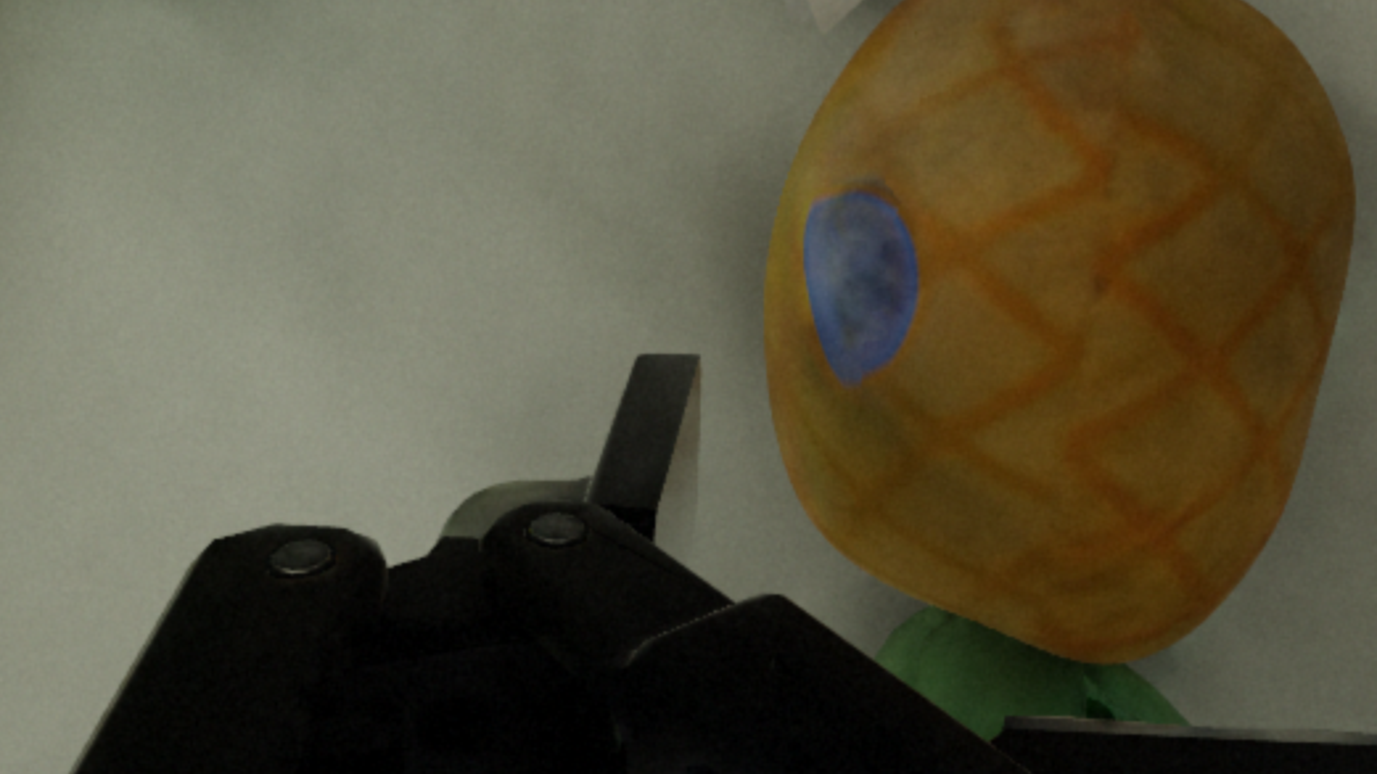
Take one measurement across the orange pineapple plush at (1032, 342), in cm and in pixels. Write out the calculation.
Real size ~ 7.6 cm
Edge pixels: (766, 274), (1313, 414)
Size in pixels = sqrt((1313 - 766)**2 + (414 - 274)**2) = 565 px
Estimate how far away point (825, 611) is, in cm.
25.2
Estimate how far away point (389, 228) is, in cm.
24.5
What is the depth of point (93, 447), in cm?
24.6
